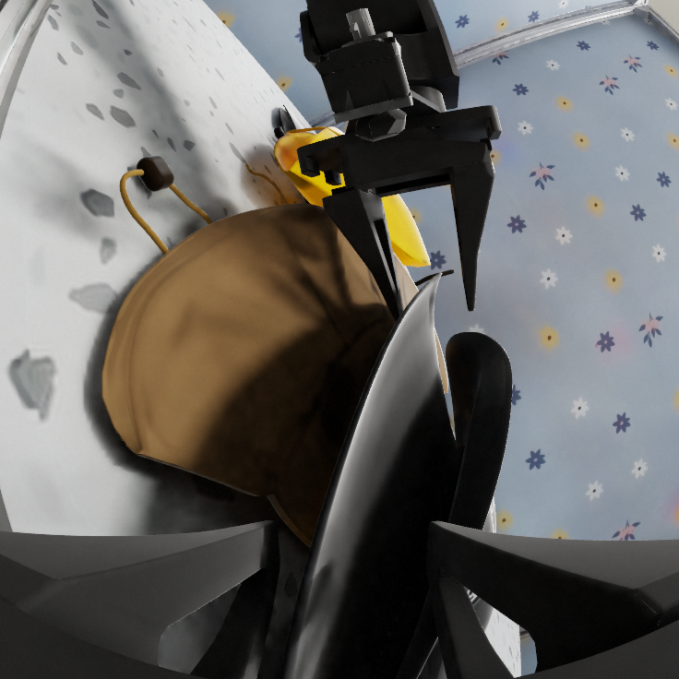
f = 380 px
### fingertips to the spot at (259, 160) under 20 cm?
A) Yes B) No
B

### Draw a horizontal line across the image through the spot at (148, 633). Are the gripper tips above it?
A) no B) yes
B

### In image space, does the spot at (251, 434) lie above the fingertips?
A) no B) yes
B

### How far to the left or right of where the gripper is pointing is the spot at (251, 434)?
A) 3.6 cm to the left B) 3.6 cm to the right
A

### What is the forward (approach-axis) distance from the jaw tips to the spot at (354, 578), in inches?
0.5 in

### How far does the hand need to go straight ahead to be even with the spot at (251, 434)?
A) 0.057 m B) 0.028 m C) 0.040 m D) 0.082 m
C

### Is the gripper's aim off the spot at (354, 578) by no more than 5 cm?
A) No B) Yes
B

